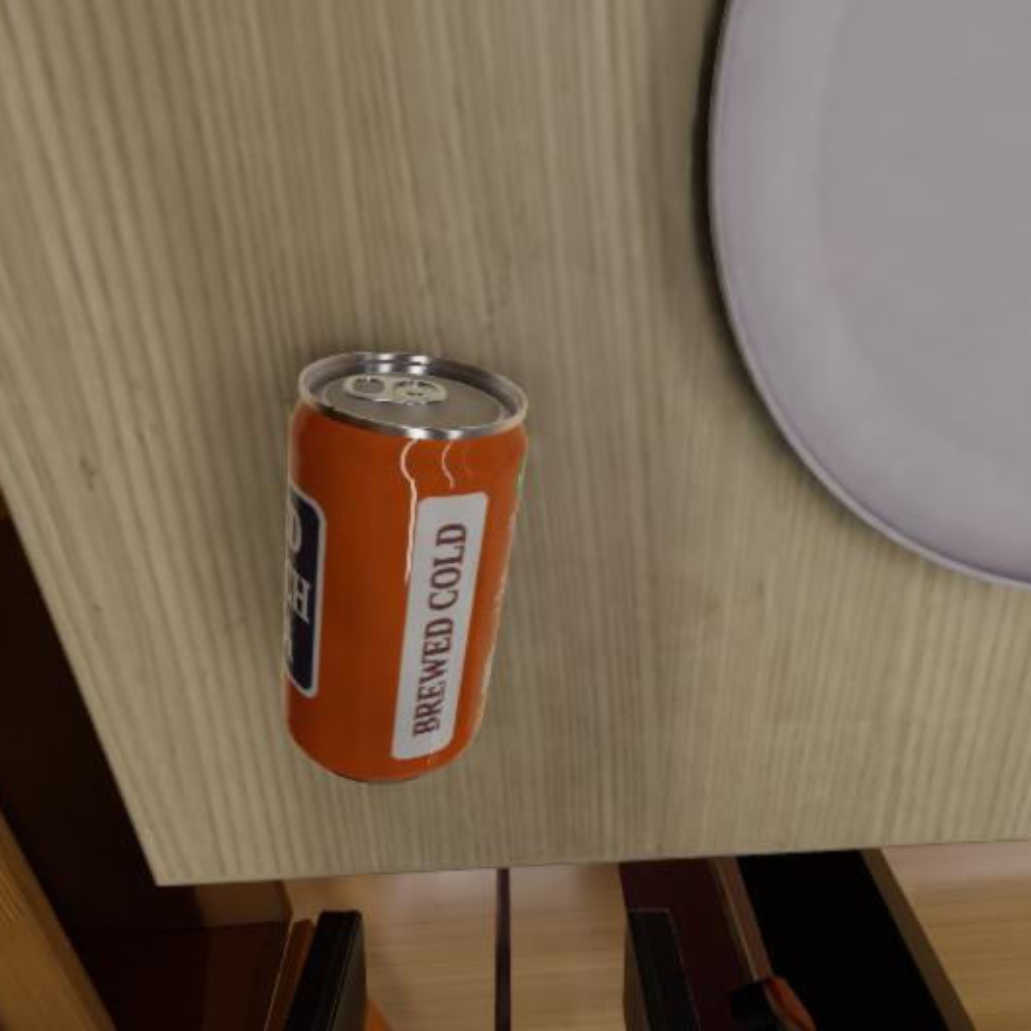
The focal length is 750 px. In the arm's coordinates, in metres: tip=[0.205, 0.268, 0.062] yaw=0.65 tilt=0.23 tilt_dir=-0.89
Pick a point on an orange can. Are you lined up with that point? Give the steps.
Orange can: at (360, 468)
Where the gripper would land: (501, 585)
Gap right in the image ≈ -0.028 m
Gap up in the image ≈ 0.065 m
Image right, in the arm's axes = (cos(yaw), sin(yaw)) = (cos(0.65), sin(0.65)) = (0.796, 0.605)
Image up, in the arm's axes = (-sin(yaw), cos(yaw)) = (-0.605, 0.796)
Move = gap right * image right + gap up * image up = -0.028 * (0.796, 0.605) + 0.065 * (-0.605, 0.796) = (-0.062, 0.035) m
Goal = tip + move = (0.205, 0.268) + (-0.062, 0.035) = (0.143, 0.303) m
Length of the move = sqrt((-0.062)^2 + 0.035^2) = 0.071 m
Lined up (within 0.02 m)? 0.071 >= 0.02, so no
